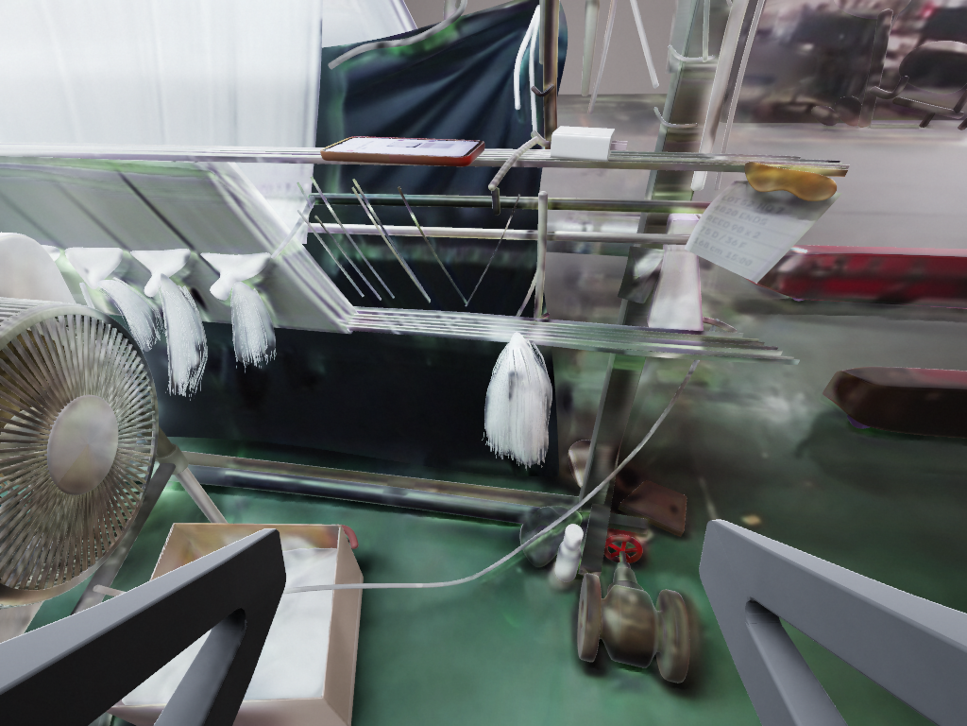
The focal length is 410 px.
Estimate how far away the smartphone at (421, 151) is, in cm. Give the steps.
Physical size ≈ 17.3 cm
Opposite edges: (323, 148), (481, 154)
Size in pixels = √((481 - 323)² + (154 - 148)²) = 158 px
Distance = focal length × physical size / size in pixels = 410 × 17.3 / 158 = 44.9 cm
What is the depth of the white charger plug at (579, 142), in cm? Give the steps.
Physical size ≈ 7.5 cm
Opposite edges: (551, 141), (626, 146)
Size in pixels = √((626 - 551)² + (146 - 141)²) = 75 px
Distance = focal length × physical size / size in pixels = 410 × 7.5 / 75 = 41.0 cm
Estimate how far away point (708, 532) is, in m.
0.084
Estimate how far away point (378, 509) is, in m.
1.158
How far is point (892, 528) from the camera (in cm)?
109.1
